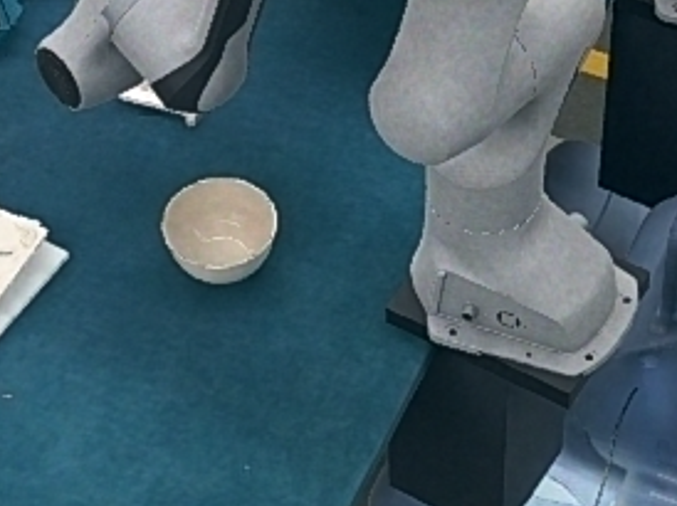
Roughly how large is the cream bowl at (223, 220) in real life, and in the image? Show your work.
Physical size ≈ 11.6 cm
Edges: (163, 230), (276, 230)
Size in pixels = 276 - 163 = 113 px
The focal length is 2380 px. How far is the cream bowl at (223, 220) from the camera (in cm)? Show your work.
Distance = focal length × physical size / size in pixels = 2380 × 11.6 / 113 = 244.3 cm
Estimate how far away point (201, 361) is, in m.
2.411
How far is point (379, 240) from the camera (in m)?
2.479
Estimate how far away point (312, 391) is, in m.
2.370
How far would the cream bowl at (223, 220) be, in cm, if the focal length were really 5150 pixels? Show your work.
Distance = focal length × physical size / size in pixels = 5150 × 11.6 / 113 = 528.7 cm
